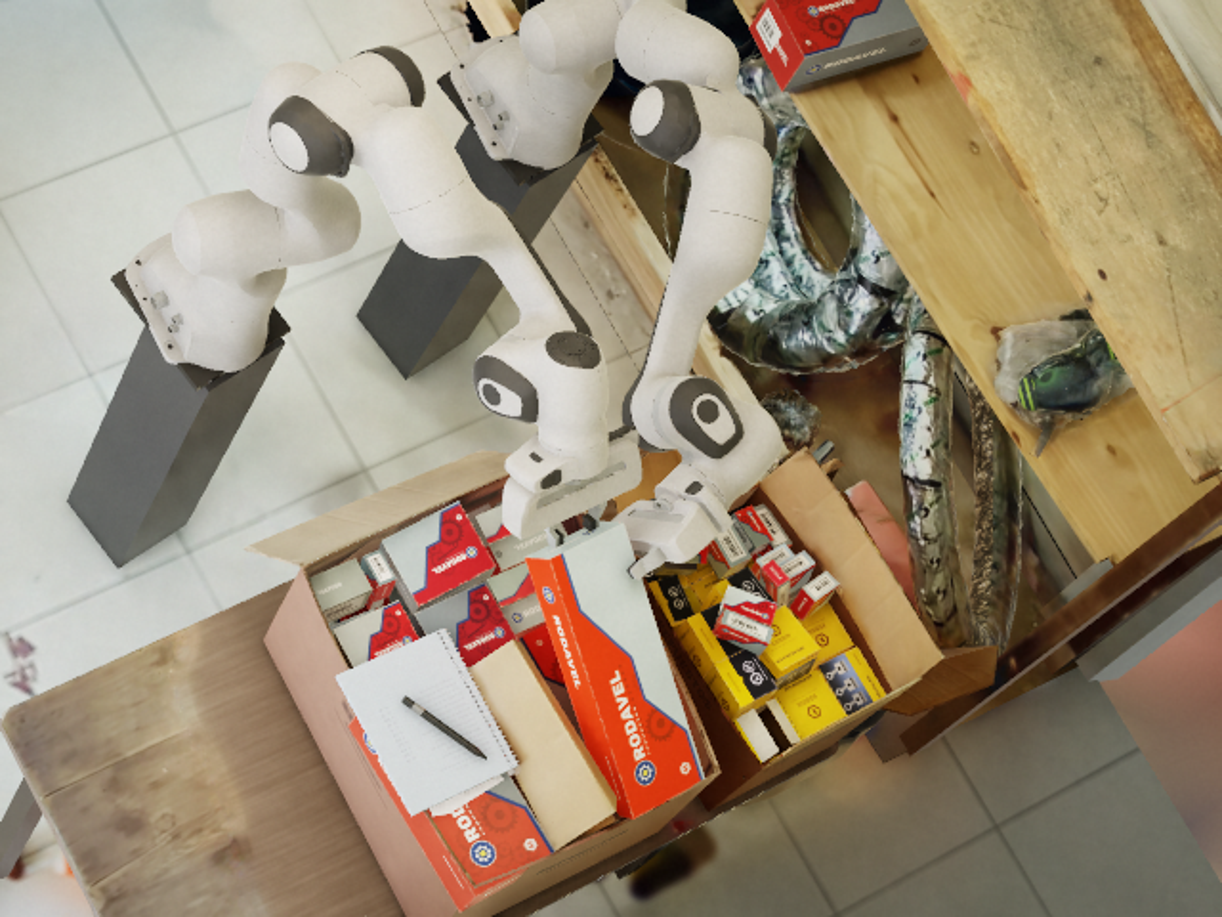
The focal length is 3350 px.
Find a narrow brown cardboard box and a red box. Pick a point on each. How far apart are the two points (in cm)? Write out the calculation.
Narrow brown cardboard box: pixel (568, 795), depth ≈ 430.9 cm
Red box: pixel (499, 826), depth ≈ 429.0 cm
Gap in the image plane ≈ 9.5 cm
Depth gap = 430.9 - 429.0 = 1.9 cm
Distance = sqrt(gap in the image plane^2 + depth gap^2) = sqrt(9.5^2 + 1.9^2) = 9.7 cm
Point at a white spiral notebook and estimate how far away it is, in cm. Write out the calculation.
Position in the image: (422, 753)
Opposite edges: (390, 651), (471, 800)
Apparent size = sqrt((471 - 390)^2 + (800 - 651)^2) = 170 px
Physical size ≈ 22.0 cm
Distance = focal length * physical size / apparent size = 3350 * 22.0 / 170 = 433.5 cm
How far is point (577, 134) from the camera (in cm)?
497.0
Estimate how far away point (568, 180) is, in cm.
514.3
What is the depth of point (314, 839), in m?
4.52
